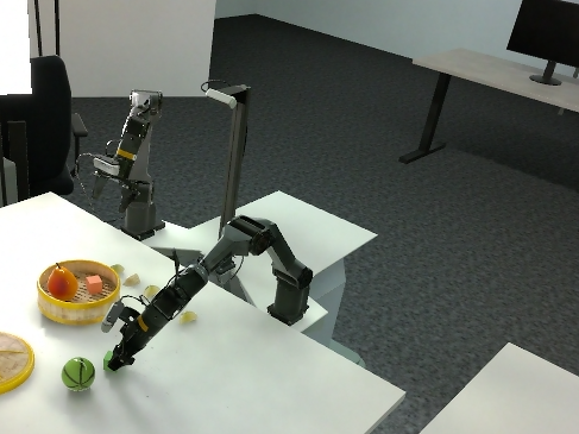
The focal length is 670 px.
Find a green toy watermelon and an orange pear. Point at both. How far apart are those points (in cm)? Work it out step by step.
Green toy watermelon: at (81, 378), depth ≈ 148.3 cm
Orange pear: at (63, 281), depth ≈ 172.9 cm
Offset in the image plane ≈ 23.4 cm
Depth offset = 172.9 - 148.3 = 24.6 cm
Straight-line distance = sqrt(offset in the image plane^2 + depth offset^2) = sqrt(23.4^2 + 24.6^2) = 34.0 cm
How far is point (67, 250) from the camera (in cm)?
203.5
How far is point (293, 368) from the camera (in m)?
1.666
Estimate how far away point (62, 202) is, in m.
2.291
